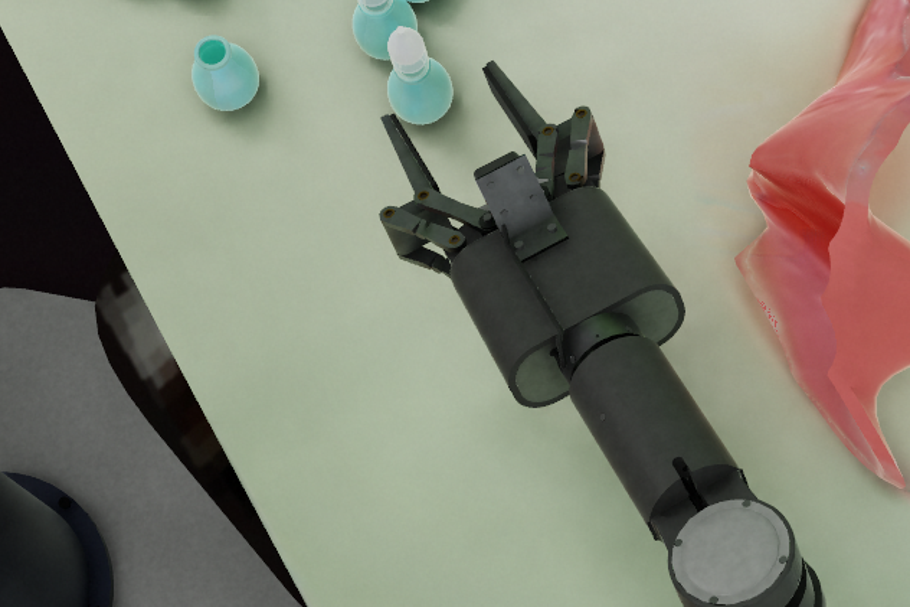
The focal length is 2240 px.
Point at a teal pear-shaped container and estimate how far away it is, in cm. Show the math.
Location: (429, 92)
Opposite edges: (390, 102), (452, 82)
Apparent size = √((452 - 390)² + (102 - 82)²) = 65 px
Actual size ≈ 3.7 cm
Distance = focal length · actual size / apparent size = 2240 · 3.7 / 65 = 127.5 cm
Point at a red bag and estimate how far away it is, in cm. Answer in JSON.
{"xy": [894, 300], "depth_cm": 116.0}
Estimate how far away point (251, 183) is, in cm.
127.3
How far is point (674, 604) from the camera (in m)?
1.19
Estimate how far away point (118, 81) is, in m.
1.29
